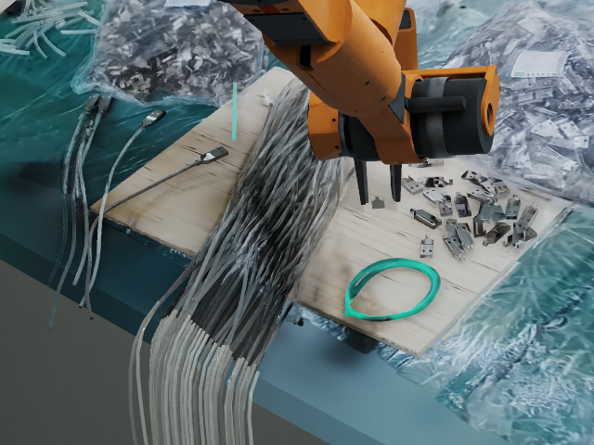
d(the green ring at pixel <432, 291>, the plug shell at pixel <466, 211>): 0.13 metres.
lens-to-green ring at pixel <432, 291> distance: 2.20 metres.
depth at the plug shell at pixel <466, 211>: 2.30 metres.
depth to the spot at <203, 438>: 2.19 metres.
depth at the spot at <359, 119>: 1.80 metres.
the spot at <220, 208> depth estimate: 2.34 metres.
